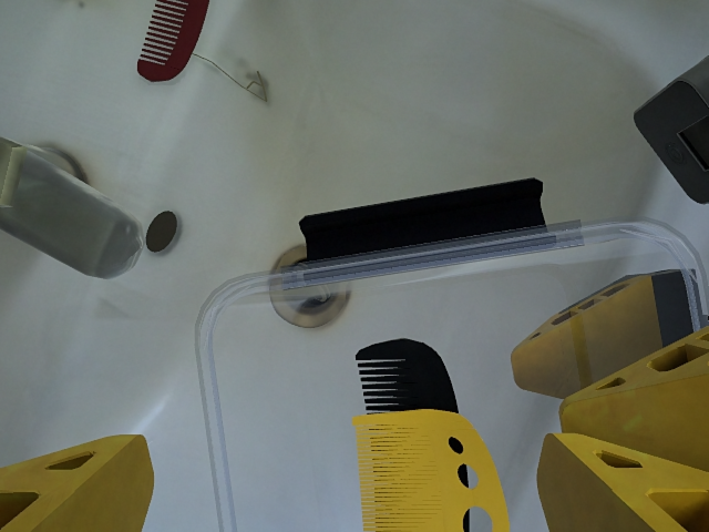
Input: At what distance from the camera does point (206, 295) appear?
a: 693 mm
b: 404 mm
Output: b
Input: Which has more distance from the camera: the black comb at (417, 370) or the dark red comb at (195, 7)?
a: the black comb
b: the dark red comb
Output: b
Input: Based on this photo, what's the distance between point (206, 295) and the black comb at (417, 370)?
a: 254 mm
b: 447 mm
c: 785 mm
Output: a
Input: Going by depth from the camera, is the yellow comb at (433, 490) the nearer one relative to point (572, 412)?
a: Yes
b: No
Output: b
